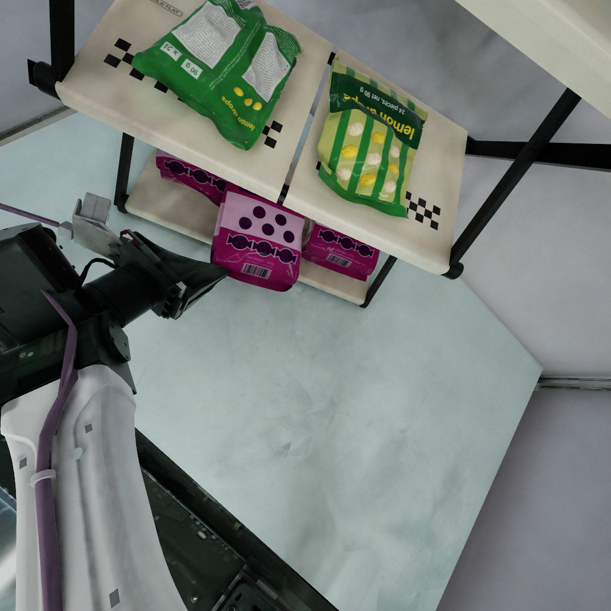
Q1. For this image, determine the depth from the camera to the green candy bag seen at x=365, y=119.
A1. 324 millimeters

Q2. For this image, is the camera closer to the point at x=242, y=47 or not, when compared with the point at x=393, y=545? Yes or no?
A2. yes

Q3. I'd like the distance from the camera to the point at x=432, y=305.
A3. 649 millimeters

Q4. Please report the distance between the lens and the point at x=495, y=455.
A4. 606 millimeters

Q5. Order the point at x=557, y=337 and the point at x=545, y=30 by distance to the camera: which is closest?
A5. the point at x=545, y=30

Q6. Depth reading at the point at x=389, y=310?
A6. 605 millimeters

